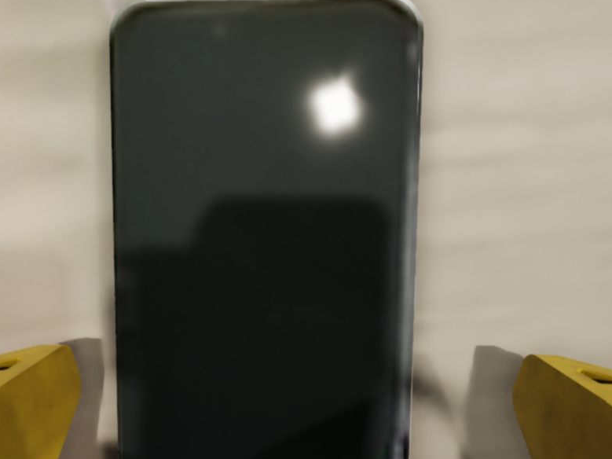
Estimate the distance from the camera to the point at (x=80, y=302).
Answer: 11.4 cm.
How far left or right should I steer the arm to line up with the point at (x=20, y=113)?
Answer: 6.9 cm left.
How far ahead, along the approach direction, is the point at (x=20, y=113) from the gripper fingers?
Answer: 4.1 cm.
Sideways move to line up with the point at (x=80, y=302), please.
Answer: 5.5 cm left.
